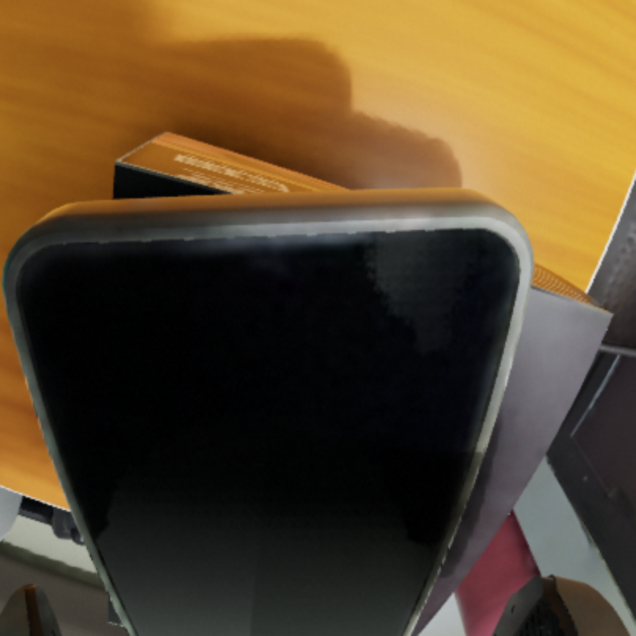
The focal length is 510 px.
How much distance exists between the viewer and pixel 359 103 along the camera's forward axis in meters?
0.135

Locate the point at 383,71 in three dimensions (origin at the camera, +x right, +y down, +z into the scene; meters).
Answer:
(0.019, -0.069, 0.131)

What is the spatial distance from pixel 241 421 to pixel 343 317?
0.024 meters

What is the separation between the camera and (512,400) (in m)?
0.099

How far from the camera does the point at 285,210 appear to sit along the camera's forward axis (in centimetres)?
6.3

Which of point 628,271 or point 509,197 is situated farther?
point 628,271

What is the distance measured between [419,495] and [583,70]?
0.438 feet

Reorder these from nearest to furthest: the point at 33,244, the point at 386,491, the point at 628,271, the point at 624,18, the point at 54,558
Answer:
the point at 33,244, the point at 386,491, the point at 624,18, the point at 628,271, the point at 54,558

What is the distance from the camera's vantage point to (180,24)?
12.1 cm

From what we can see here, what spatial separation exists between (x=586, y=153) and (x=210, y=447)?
0.145 metres

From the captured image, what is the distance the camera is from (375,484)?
9.0cm

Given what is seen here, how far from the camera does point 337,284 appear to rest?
0.068 metres

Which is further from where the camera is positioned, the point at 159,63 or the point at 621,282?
the point at 621,282

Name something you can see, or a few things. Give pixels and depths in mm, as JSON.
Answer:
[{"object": "black smartphone", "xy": [334, 381], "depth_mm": 76}]

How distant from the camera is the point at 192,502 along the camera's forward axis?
0.088 m

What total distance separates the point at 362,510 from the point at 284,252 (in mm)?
55

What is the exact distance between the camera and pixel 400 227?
6.4 cm

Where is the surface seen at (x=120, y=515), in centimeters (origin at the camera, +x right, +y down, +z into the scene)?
(-3.7, 3.9, 8.9)
